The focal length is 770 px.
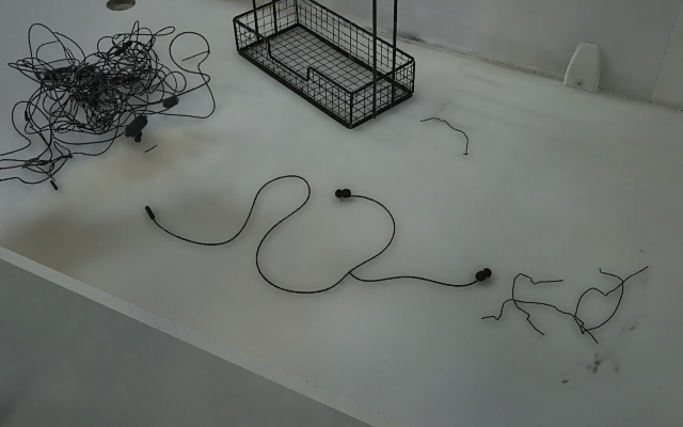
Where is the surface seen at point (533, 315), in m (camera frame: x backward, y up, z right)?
(-0.777, -0.102, 0.192)

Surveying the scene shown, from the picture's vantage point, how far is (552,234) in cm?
86.0

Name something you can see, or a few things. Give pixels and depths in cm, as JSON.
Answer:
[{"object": "black earphone cable", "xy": [338, 193], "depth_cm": 89.7}, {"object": "black wire rack", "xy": [374, 34], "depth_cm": 92.7}]

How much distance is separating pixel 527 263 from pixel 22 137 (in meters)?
0.646

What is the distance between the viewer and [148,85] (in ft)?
3.489

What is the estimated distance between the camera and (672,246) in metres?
0.847

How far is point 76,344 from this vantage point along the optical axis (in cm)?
167.3

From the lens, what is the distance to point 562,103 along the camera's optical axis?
41.01 inches

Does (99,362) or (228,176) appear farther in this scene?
(99,362)

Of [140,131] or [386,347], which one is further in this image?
[140,131]

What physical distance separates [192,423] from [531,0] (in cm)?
102.1

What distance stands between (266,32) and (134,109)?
23.8 centimetres

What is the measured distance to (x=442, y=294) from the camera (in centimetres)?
79.8

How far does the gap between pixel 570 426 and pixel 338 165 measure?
414 mm

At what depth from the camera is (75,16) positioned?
3.981 ft

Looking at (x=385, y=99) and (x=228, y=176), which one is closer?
(x=228, y=176)

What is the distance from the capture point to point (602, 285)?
0.805 meters

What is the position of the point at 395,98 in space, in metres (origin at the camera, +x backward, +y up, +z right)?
(-1.030, 0.153, 0.072)
